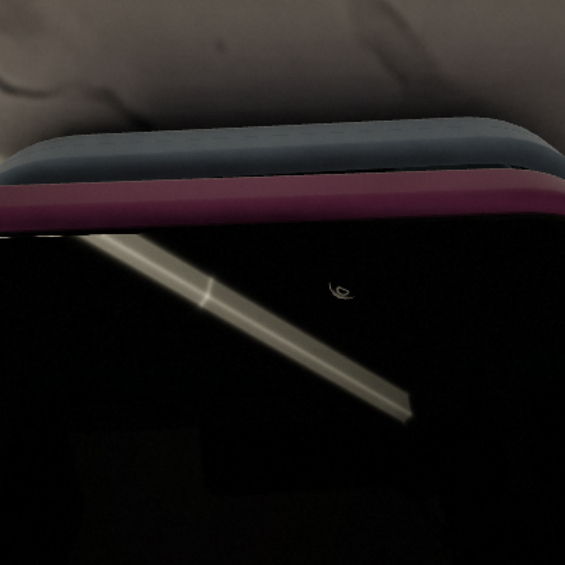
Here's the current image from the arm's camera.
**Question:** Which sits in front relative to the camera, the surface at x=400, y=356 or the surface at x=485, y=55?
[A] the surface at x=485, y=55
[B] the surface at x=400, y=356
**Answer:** B

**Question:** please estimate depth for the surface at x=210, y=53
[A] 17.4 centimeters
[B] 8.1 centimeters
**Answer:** B

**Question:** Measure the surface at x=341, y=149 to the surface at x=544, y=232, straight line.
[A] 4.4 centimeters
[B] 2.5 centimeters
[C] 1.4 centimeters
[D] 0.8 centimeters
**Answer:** B

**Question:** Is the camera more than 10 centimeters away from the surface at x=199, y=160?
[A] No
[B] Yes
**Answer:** A

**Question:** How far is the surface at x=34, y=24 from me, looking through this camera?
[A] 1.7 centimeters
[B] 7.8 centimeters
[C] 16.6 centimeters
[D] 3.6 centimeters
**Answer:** B

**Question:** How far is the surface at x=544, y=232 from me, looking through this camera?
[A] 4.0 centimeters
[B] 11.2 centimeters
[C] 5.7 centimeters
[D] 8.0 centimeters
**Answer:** C

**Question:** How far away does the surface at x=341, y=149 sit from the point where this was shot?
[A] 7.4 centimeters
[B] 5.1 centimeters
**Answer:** A

